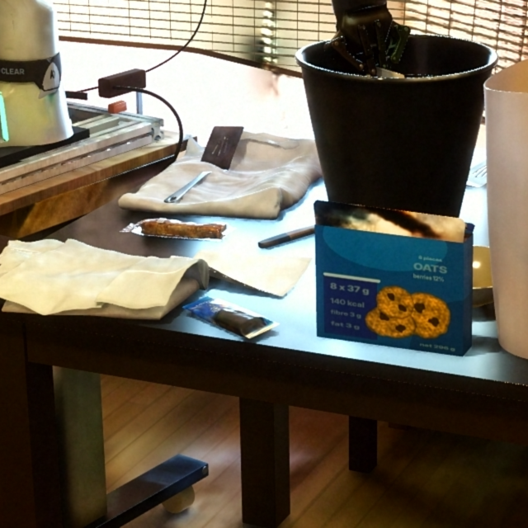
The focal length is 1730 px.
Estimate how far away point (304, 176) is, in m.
2.712
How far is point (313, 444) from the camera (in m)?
3.610
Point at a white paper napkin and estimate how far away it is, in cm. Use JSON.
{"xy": [233, 271], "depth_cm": 236.0}
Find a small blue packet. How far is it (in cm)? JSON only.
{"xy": [212, 313], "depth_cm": 216.8}
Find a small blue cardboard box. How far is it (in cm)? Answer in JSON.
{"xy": [412, 265], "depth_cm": 204.7}
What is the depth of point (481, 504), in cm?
333.9
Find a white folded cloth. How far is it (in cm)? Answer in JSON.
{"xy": [88, 288], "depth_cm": 223.8}
